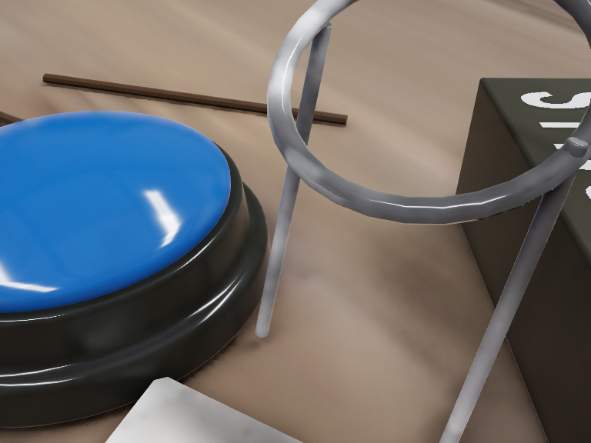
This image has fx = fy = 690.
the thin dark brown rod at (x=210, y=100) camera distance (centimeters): 24.1
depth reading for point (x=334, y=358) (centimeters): 15.6
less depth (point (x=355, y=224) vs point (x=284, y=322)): point (x=284, y=322)
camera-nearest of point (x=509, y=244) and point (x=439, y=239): point (x=509, y=244)
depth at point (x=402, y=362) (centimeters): 15.5
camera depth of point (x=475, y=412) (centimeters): 14.5
